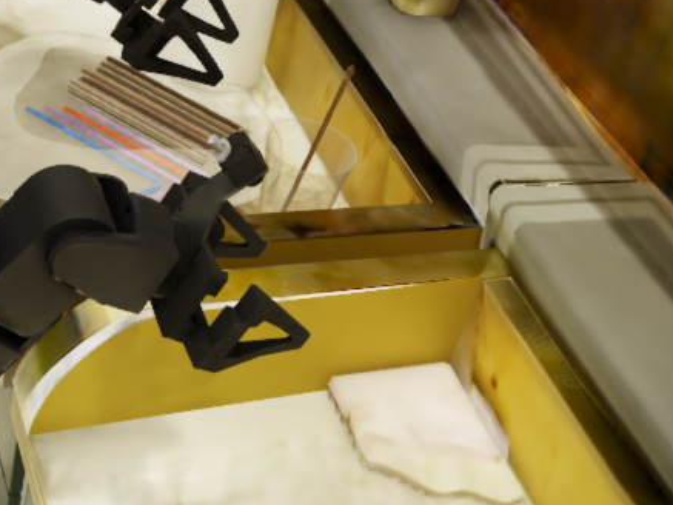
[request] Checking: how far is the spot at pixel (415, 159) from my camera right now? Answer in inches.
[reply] 46.6 in
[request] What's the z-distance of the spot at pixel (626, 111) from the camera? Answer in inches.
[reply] 47.7 in
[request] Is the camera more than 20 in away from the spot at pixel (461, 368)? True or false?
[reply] true
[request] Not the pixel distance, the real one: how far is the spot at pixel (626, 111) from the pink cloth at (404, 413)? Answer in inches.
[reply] 16.2 in
